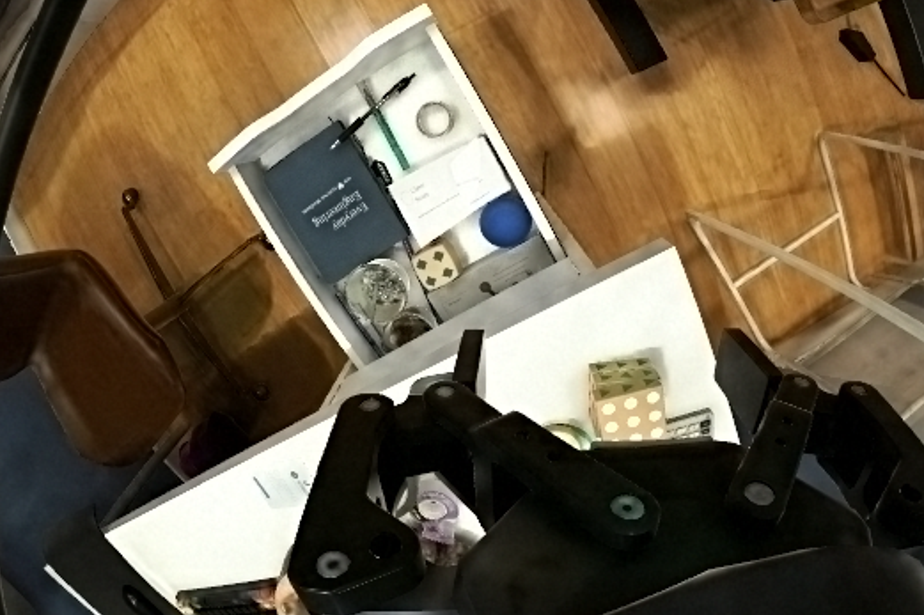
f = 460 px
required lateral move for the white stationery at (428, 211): Left.
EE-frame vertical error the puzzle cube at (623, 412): Down by 13.7 cm.
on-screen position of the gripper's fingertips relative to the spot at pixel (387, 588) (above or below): Above.
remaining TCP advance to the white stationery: 41.3 cm.
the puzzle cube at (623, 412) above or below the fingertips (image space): Below.
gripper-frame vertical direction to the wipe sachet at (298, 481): Down.
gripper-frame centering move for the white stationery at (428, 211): Left by 14.5 cm / down by 2.5 cm.
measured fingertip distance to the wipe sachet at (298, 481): 42.0 cm.
